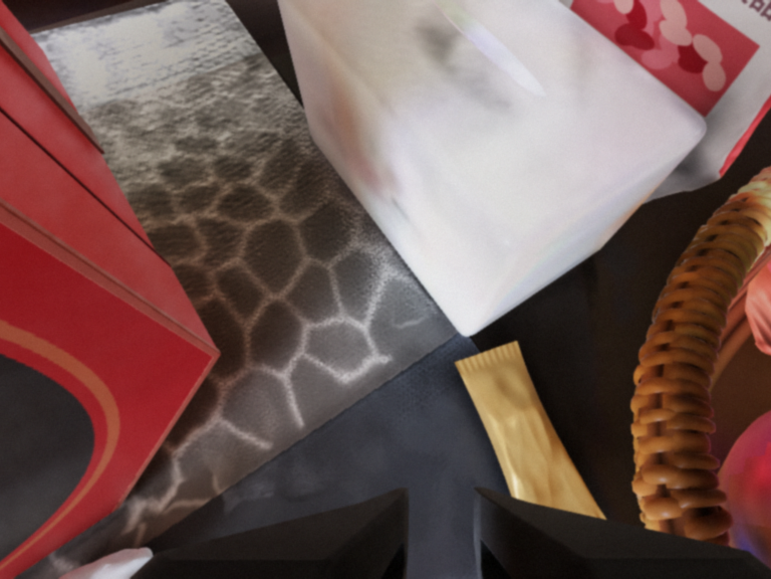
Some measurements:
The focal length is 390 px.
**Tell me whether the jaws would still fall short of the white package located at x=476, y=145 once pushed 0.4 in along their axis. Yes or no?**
Yes

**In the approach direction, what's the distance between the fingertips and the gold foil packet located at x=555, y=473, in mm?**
62 mm

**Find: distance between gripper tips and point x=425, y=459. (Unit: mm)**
73 mm

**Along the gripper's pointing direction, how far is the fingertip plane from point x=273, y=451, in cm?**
6.7 cm

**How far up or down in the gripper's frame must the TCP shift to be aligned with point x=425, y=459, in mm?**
15 mm down

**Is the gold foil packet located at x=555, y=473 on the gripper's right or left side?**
Right

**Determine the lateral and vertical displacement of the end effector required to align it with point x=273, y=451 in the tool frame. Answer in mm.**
73 mm left, 10 mm down

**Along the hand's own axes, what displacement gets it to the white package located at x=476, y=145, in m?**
0.012 m right, 0.110 m up, 0.024 m forward

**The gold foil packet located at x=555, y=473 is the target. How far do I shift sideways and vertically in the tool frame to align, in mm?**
51 mm right, 18 mm down

